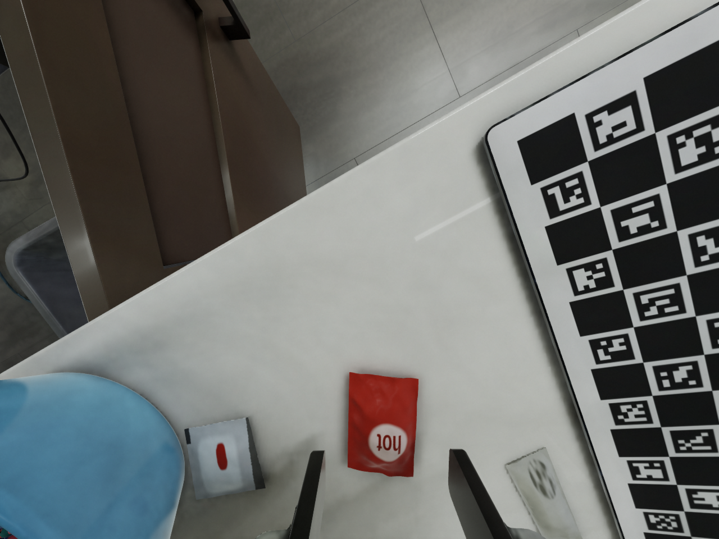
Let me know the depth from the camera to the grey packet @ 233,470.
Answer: 0.134m.
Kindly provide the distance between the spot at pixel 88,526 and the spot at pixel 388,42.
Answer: 1.222m.
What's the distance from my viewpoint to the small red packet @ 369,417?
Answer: 0.119m.
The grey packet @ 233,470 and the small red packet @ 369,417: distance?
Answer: 0.092m.
